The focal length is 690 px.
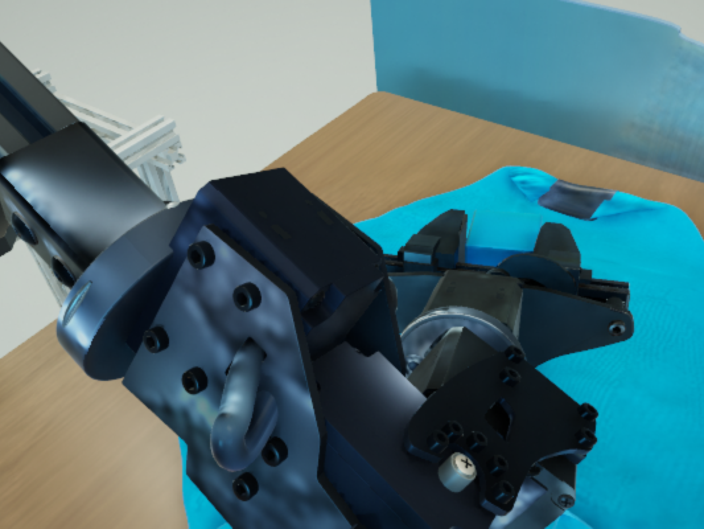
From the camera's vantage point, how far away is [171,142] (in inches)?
22.85

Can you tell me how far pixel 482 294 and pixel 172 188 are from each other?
476 mm

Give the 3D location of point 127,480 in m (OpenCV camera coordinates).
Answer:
(-0.100, 0.096, 0.310)

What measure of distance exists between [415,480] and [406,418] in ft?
0.05

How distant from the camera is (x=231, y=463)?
0.400ft

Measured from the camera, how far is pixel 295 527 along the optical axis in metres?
0.13

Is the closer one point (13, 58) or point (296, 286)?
point (296, 286)

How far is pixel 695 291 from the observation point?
0.36 meters

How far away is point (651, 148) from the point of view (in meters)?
0.51

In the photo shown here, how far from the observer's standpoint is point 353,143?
0.50 m

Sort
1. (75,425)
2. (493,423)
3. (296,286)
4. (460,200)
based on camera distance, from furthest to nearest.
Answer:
1. (460,200)
2. (75,425)
3. (493,423)
4. (296,286)

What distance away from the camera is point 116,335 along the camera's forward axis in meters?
0.14

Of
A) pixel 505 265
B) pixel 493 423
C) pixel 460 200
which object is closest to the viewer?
pixel 493 423

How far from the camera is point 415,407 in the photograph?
14.5cm

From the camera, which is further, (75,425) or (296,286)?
(75,425)

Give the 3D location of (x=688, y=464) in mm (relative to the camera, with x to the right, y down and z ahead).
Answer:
(142, 84, 284)

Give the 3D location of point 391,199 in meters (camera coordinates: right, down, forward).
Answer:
(0.026, -0.043, 0.448)

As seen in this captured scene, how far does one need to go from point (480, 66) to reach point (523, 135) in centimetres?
10.2

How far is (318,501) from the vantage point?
130 millimetres

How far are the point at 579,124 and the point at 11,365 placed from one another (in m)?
0.43

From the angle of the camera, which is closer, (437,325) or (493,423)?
(493,423)

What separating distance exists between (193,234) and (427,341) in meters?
0.09
